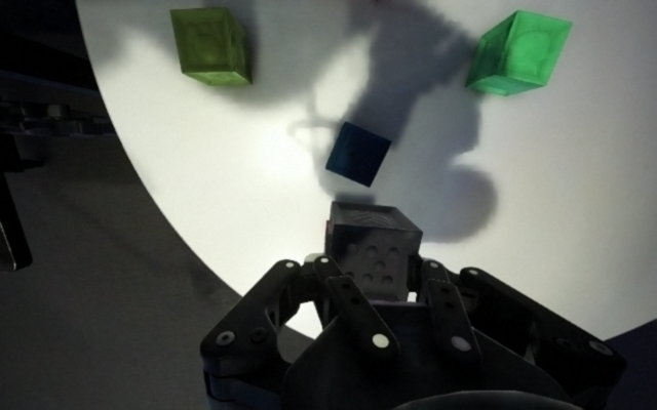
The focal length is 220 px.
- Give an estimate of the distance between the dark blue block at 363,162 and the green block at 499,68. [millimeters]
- Estimated: 157 millimeters.
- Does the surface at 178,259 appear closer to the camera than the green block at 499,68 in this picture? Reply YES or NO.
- NO
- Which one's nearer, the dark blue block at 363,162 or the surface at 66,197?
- The dark blue block at 363,162 is nearer the lens.
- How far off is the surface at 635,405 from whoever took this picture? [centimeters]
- The camera is 61.0 centimeters from the surface at 635,405.
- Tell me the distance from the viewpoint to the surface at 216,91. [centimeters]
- 27.7 centimeters, roughly.
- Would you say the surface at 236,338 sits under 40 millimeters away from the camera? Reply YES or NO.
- NO
